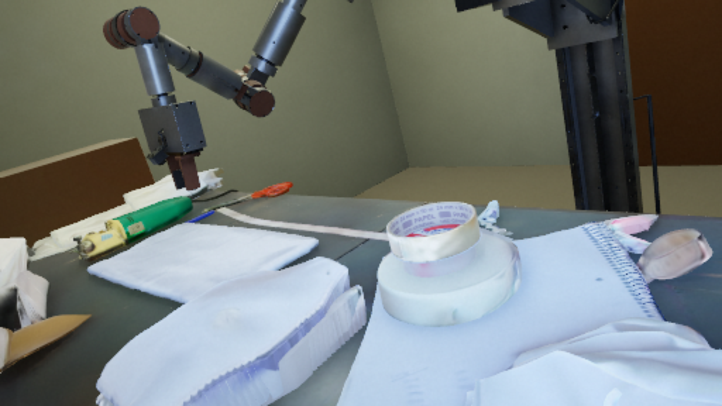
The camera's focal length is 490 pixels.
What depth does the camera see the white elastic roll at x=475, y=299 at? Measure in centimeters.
39.0
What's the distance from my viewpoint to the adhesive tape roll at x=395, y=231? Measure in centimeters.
45.8
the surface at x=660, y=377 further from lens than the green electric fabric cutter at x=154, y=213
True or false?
false
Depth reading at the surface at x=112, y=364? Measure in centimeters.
40.5
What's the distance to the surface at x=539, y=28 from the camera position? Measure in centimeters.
101.7
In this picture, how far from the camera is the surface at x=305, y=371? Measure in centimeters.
39.4
